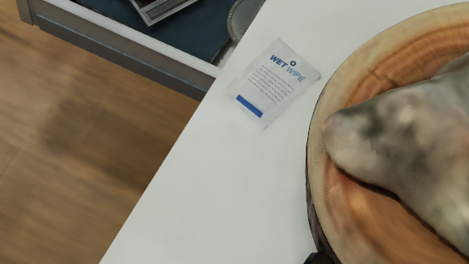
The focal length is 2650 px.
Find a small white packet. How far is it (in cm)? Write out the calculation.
Position in the image: (279, 68)
Endpoints: (242, 110), (299, 55)
Size in pixels = √((299 - 242)² + (110 - 55)²) = 79 px
True size ≈ 8.0 cm
Depth = focal length · true size / size in pixels = 2650 · 8.0 / 79 = 268.4 cm
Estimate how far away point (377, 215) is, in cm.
239.7
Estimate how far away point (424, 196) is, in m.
2.365
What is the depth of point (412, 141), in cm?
236.8
